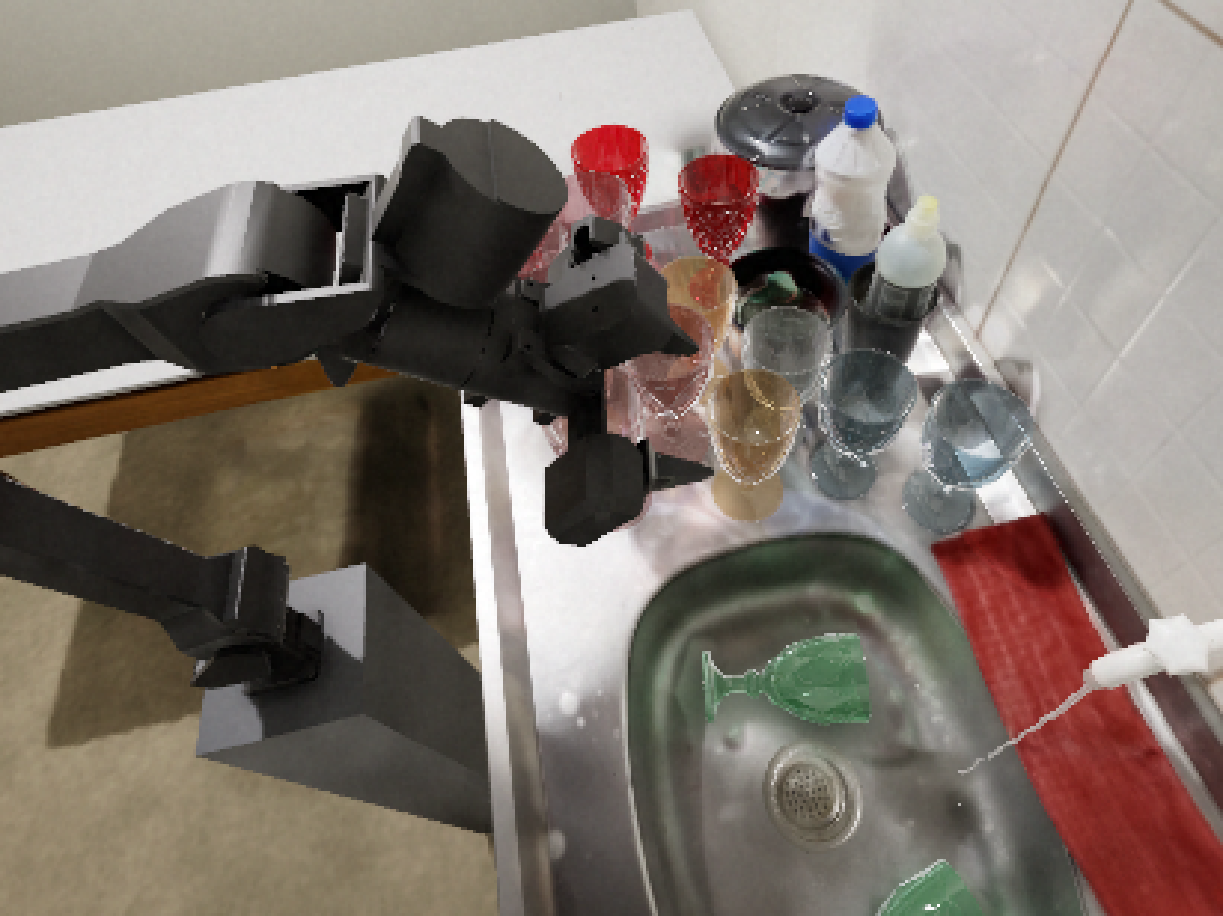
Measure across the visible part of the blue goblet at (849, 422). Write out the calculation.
True size ≈ 7.1 cm
Opposite edges: (818, 420), (903, 428)
Size in the image = sqrt((903 - 818)^2 + (428 - 420)^2) = 85 px
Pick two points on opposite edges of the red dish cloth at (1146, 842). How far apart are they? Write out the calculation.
True size ≈ 10.2 cm
Opposite edges: (1086, 881), (1201, 808)
Size in the image = sqrt((1201 - 1086)^2 + (881 - 808)^2) = 136 px
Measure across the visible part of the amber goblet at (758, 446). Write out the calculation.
True size ≈ 6.4 cm
Opposite edges: (714, 446), (790, 446)
Size in the image = 790 - 714 = 76 px
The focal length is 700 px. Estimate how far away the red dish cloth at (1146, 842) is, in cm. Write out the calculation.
Distance = focal length * true size / size in the image = 700 * 10.2 / 136 = 52.5 cm
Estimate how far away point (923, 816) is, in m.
0.65
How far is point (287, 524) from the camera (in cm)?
177.7
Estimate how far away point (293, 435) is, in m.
1.94
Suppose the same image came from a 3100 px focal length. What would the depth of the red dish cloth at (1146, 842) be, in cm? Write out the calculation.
Distance = focal length * true size / size in the image = 3100 * 10.2 / 136 = 232.5 cm
